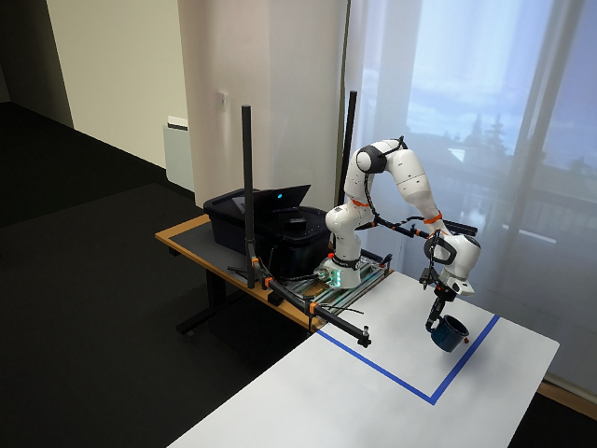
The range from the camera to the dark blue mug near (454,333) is 1.5 m.
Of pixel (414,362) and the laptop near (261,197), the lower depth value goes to pixel (414,362).
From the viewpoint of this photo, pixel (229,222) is 2.2 m away.
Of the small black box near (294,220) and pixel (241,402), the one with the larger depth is the small black box near (294,220).
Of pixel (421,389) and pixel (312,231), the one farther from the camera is pixel (312,231).
